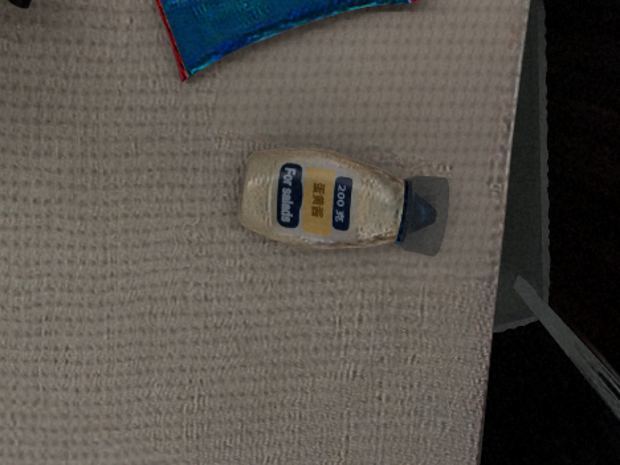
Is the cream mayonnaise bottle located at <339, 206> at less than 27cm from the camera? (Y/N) N
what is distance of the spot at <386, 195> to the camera Approx. 57.0cm
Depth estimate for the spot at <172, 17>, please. Approx. 55.3cm
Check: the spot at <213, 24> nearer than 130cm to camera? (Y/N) Y
